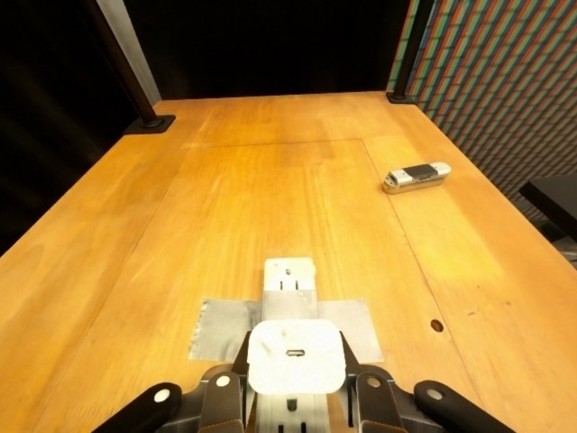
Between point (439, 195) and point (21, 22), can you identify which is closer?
point (439, 195)

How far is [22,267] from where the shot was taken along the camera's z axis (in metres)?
0.23

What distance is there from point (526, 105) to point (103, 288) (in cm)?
114.0

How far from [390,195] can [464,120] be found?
27.52 inches

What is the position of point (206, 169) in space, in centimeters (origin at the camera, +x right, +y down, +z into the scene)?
(-12.8, -7.4, 32.8)

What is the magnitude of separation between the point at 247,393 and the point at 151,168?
1.166ft

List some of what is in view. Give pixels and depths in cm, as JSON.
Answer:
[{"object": "white charging adaptor", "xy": [282, 369], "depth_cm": 8.8}]

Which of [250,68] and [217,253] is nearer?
[217,253]

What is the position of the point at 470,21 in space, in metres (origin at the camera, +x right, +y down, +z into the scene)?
(0.448, -0.481, 0.517)

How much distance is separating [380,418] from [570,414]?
0.613 feet

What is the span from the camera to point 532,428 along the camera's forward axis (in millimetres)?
133

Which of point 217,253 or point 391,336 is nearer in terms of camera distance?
point 391,336

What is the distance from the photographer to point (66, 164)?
34.1 cm

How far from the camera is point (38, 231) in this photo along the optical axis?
258mm

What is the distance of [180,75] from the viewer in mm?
496

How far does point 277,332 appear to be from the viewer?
9.7 centimetres

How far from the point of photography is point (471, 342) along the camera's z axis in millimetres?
164

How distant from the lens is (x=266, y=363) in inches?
3.52
